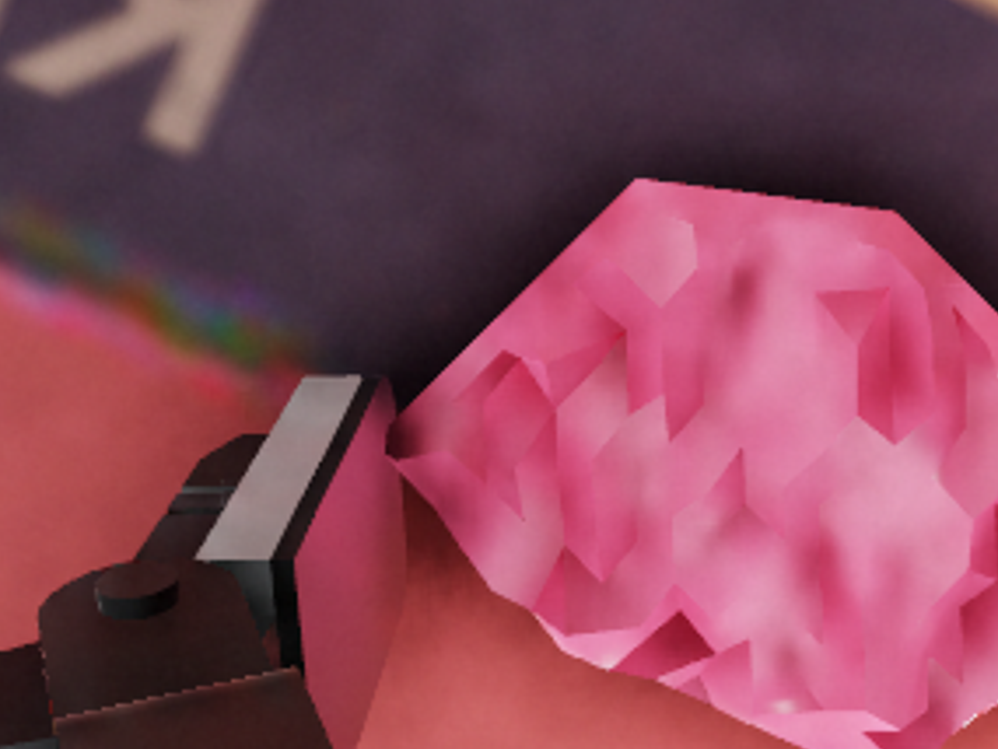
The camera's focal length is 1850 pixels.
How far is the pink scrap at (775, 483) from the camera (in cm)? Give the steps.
True size: about 5.4 cm
Opposite edges: (553, 261), (996, 703)
Apparent size = sqrt((996 - 553)^2 + (703 - 261)^2) = 626 px
Depth = focal length * true size / apparent size = 1850 * 5.4 / 626 = 16.0 cm
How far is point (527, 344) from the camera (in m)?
0.143
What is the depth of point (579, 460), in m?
0.148
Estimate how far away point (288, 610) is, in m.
0.122
